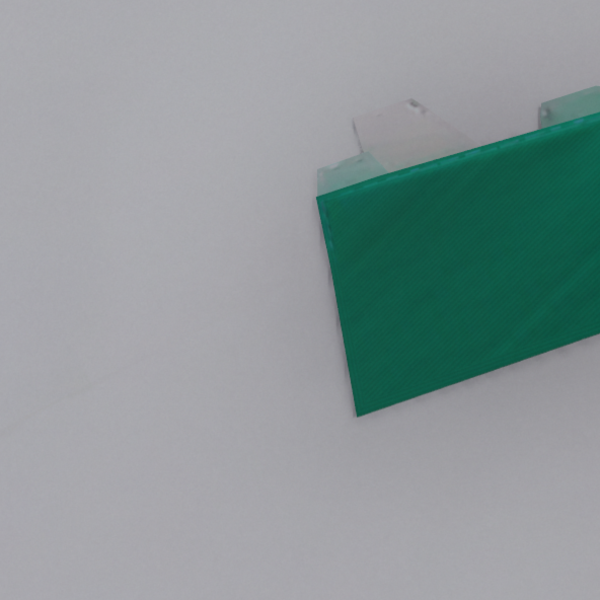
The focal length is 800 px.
> What's nearer the camera in this picture, point (147,315) or point (593,435)?
point (593,435)
> How far off is point (74,273) from whoever took this picture, in centimeters? No need to be exact. Leave out the unit.
29
> Report the depth value at the green flat slab seen at (473,264). Give it in centimeters. No need to be exact. Leave out the unit.
25
